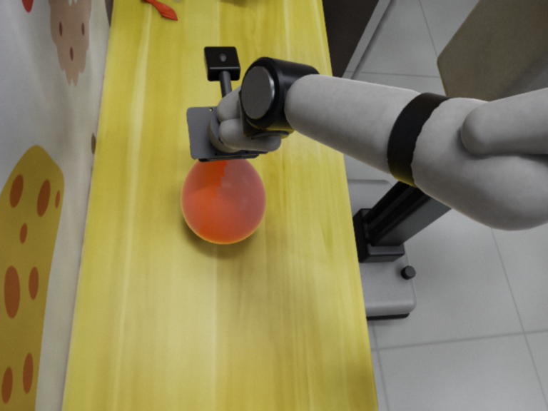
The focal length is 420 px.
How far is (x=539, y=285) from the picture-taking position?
163.1 centimetres

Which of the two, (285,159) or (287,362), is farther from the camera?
(285,159)

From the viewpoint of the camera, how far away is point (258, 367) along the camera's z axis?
2.077ft

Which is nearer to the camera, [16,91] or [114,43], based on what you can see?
[16,91]

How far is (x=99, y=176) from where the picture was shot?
2.329 ft

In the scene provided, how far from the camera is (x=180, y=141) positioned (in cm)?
76.3

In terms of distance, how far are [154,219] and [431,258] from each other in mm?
1219

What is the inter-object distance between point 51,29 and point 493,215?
1.478 ft

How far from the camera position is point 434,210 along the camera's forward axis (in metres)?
1.02

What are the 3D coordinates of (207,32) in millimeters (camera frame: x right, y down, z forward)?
(-138, -359, 877)

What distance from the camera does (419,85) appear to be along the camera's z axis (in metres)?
1.95

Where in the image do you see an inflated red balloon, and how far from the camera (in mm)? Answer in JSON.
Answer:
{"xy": [230, 205], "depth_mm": 597}

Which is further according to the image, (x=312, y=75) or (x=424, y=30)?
(x=424, y=30)

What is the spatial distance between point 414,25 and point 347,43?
0.97 metres

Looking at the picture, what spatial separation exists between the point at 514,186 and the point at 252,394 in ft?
1.70

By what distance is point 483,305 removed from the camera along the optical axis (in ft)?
5.10

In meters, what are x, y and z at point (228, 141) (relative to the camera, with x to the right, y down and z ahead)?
(-0.051, -0.073, 0.479)

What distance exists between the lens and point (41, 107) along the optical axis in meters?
0.38
